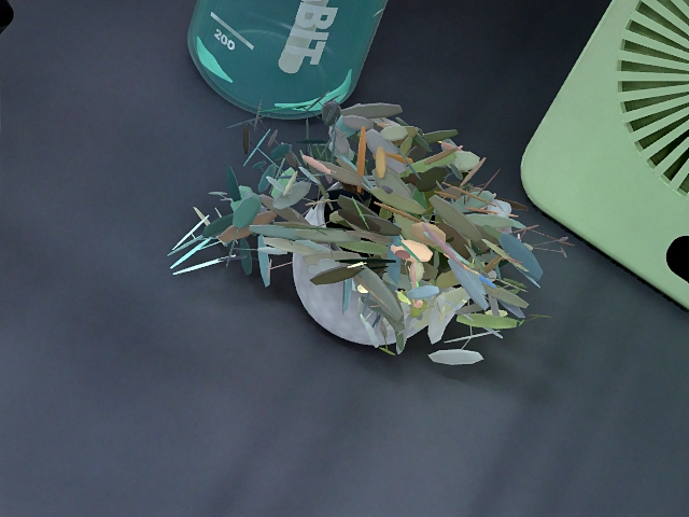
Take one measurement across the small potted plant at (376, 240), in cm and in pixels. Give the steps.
True size ≈ 8.5 cm
Edges: (340, 336), (419, 128)
Size in pixels = sqrt((419 - 340)^2 + (336 - 128)^2) = 222 px
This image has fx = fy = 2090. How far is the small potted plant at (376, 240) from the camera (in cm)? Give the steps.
Distance = focal length * true size / size in pixels = 2090 * 8.5 / 222 = 80.0 cm
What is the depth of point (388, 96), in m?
0.923
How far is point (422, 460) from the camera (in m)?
0.777
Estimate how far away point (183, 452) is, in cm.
74.7
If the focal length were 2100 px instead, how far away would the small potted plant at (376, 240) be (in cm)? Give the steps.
Distance = focal length * true size / size in pixels = 2100 * 8.5 / 222 = 80.4 cm
